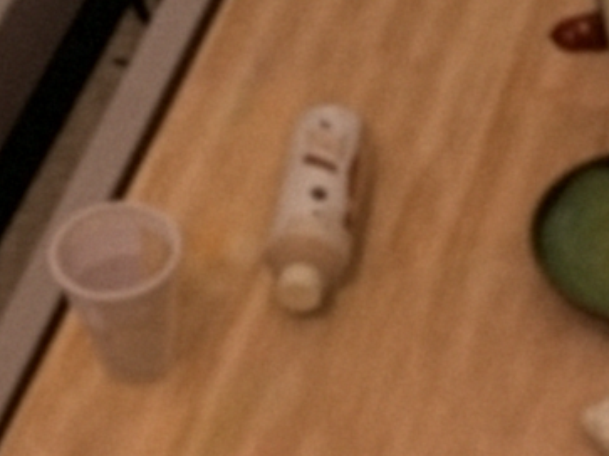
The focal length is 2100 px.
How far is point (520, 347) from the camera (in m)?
1.721
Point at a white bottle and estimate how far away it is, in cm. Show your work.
Pixel: (322, 227)
Edge pixels: (281, 187), (358, 202)
Apparent size = √((358 - 281)² + (202 - 187)²) = 78 px
Actual size ≈ 6.7 cm
Distance = focal length × actual size / apparent size = 2100 × 6.7 / 78 = 180.4 cm
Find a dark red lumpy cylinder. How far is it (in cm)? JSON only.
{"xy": [594, 39], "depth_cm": 181.9}
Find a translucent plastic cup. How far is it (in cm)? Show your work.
Pixel: (131, 274)
Edge pixels: (114, 202), (114, 378)
Apparent size = 378 - 202 = 176 px
Actual size ≈ 14.6 cm
Distance = focal length × actual size / apparent size = 2100 × 14.6 / 176 = 174.2 cm
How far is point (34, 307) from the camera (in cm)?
224.1
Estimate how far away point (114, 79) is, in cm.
263.8
